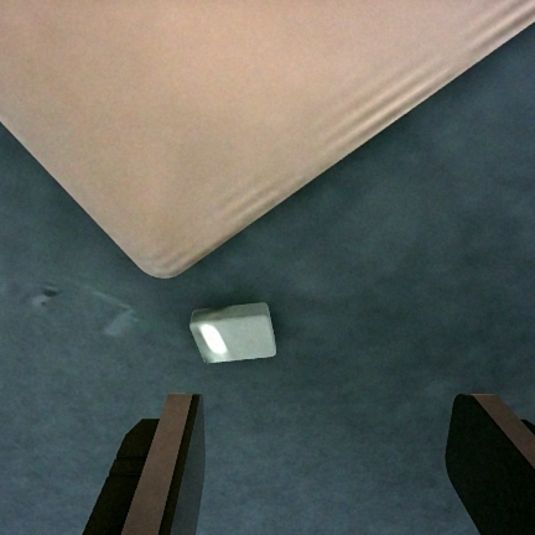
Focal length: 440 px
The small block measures 3 cm across.
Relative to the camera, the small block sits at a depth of 16 cm.
